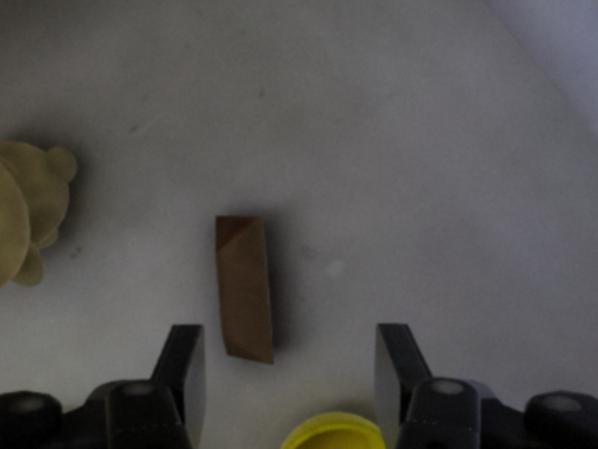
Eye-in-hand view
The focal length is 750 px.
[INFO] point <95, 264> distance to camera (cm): 33.7
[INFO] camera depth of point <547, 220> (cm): 34.4
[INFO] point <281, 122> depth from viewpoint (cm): 33.4
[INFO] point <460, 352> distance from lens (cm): 34.9
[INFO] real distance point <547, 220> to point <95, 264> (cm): 20.6
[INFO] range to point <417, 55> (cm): 33.4
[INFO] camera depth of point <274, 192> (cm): 33.7
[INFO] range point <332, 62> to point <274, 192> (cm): 6.3
